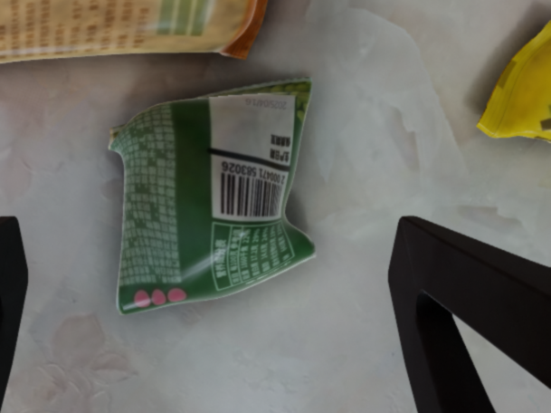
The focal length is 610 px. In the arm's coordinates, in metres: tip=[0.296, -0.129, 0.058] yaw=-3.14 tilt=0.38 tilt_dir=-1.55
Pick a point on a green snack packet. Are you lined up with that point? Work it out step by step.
Green snack packet: pixel (207, 221)
Spot straight below the gripper: (208, 207)
Gap right in the image ≈ 0.000 m
Gap up in the image ≈ -0.004 m
Image right, in the arm's axes = (cos(yaw), sin(yaw)) = (cos(-3.14), sin(-3.14)) = (-1.000, -0.002)
Image up, in the arm's axes = (-sin(yaw), cos(yaw)) = (0.002, -1.000)
Move = gap right * image right + gap up * image up = 0.000 * (-1.000, -0.002) + (-0.004) * (0.002, -1.000) = (0.000, 0.004) m
New position = tip + move = (0.296, -0.129) + (0.000, 0.004) = (0.296, -0.125) m
Distance to move = sqrt(0.000^2 + 0.004^2) = 0.004 m
Lined up (within 0.02 m)? 0.004 < 0.02, so yes
